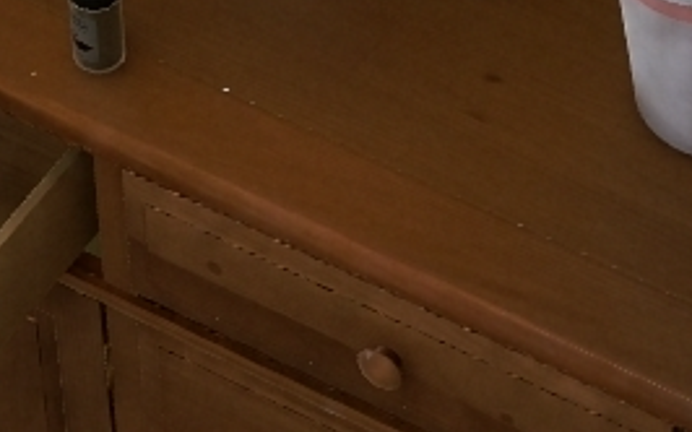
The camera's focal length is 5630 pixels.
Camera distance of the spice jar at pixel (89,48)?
Its depth is about 15.1 ft.
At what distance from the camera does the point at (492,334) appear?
That's 14.6 ft.
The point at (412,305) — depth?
I'd say 15.1 ft.
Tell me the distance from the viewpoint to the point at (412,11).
I'd estimate 15.3 ft.
